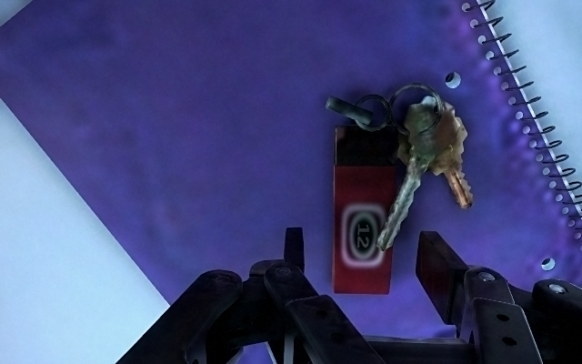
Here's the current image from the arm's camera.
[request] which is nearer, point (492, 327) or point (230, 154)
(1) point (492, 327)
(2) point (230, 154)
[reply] (1)
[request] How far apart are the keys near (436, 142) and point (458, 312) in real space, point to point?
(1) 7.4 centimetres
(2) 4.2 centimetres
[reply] (1)
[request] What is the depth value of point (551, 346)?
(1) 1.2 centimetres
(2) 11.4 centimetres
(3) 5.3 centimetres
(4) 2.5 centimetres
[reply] (2)
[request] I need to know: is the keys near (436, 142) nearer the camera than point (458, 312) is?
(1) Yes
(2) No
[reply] (2)
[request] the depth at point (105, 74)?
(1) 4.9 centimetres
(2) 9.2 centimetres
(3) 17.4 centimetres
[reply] (3)
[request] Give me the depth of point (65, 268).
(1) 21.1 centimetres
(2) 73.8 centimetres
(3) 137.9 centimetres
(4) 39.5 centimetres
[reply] (1)
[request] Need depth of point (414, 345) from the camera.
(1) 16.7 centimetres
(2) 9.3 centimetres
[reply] (2)
